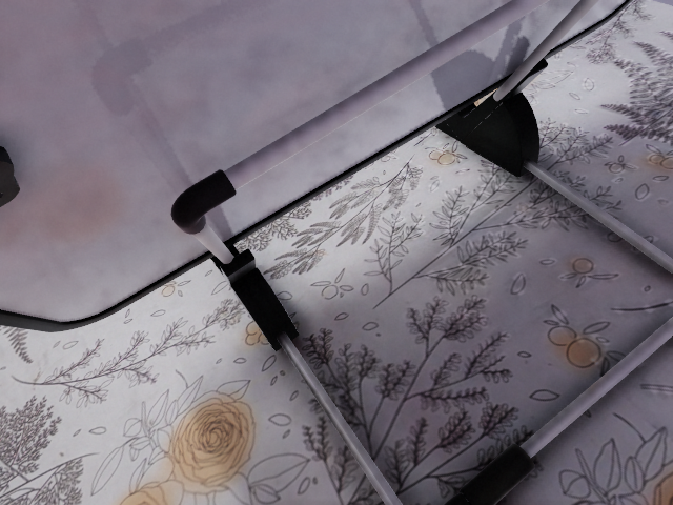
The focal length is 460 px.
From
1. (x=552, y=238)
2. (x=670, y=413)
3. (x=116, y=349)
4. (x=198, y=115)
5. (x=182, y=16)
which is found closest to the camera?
(x=182, y=16)

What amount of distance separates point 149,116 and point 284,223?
0.169 m

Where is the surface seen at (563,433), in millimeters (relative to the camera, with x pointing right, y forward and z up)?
(83, 168, -66)

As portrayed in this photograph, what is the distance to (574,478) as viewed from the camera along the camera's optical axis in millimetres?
159

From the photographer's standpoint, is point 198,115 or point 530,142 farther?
point 530,142

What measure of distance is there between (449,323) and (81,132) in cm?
16.2

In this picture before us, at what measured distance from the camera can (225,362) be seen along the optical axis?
221 mm

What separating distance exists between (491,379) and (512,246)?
6.8 centimetres

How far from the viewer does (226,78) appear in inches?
4.10

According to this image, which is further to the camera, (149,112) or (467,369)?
(467,369)

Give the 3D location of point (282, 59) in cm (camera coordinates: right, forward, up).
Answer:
(-1.3, 11.0, 4.6)

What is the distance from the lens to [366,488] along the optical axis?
0.566 ft

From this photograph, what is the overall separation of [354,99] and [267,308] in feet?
0.385

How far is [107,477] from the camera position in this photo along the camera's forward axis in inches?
7.87

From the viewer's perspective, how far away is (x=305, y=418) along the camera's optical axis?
19.5 cm

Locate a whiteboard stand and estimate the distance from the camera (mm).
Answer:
(238, 278), 196 mm

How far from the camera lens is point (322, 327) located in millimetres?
220

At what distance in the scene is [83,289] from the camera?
6.12 inches
